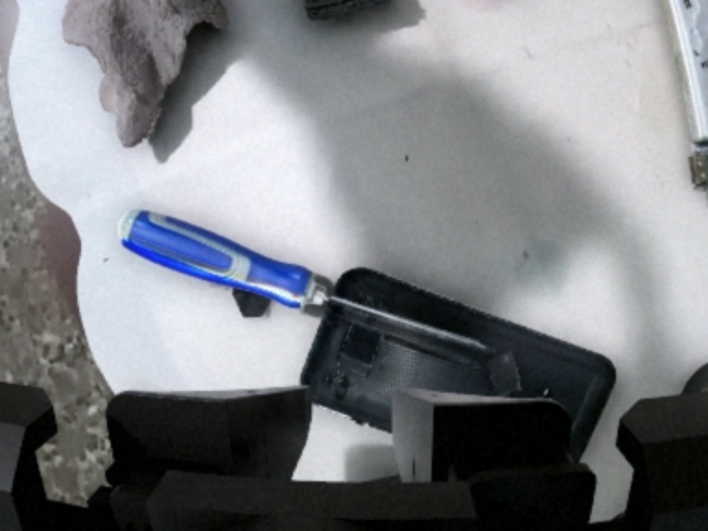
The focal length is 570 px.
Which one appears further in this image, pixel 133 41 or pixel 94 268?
pixel 94 268

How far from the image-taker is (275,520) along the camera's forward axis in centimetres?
7.4

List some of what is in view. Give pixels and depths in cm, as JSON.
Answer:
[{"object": "blue screwdriver", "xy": [224, 257], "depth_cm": 23.8}, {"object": "silver pouch battery", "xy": [705, 61], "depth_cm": 23.2}]

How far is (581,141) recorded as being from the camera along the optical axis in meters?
0.249

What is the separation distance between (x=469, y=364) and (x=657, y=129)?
0.489 ft

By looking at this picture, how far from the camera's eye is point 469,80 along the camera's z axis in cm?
24.9

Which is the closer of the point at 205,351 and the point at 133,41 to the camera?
the point at 133,41

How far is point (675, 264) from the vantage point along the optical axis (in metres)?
0.253

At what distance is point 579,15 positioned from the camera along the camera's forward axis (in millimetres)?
244

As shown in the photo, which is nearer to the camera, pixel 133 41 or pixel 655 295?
pixel 133 41

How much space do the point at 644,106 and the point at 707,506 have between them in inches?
8.86

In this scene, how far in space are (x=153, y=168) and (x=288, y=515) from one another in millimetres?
217

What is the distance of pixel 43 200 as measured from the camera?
0.854 feet

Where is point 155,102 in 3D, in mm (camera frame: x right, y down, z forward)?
(-90, -72, 235)

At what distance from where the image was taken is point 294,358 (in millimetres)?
262

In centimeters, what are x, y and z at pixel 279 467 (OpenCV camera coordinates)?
(-2.0, 5.4, 14.3)

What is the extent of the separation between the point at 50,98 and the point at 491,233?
9.14 inches

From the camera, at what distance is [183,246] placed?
0.236 meters
